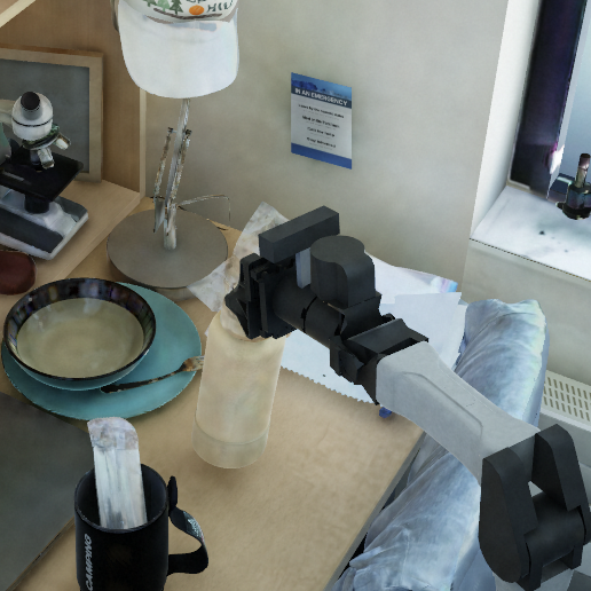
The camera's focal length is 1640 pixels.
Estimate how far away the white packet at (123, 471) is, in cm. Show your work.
True size: about 5.0 cm
Edges: (95, 475), (140, 469)
Size in the image = sqrt((140 - 95)^2 + (475 - 469)^2) = 45 px
Depth = focal length * true size / size in the image = 1640 * 5.0 / 45 = 182.2 cm
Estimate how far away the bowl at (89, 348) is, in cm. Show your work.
True size: about 19.8 cm
Edges: (4, 343), (155, 324)
Size in the image = sqrt((155 - 4)^2 + (343 - 324)^2) = 152 px
Depth = focal length * true size / size in the image = 1640 * 19.8 / 152 = 213.6 cm
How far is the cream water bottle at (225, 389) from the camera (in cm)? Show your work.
True size: about 8.9 cm
Edges: (200, 385), (273, 399)
Size in the image = sqrt((273 - 200)^2 + (399 - 385)^2) = 74 px
Depth = focal length * true size / size in the image = 1640 * 8.9 / 74 = 197.2 cm
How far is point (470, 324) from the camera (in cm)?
220.1
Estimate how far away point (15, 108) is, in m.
2.233
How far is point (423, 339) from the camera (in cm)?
166.0
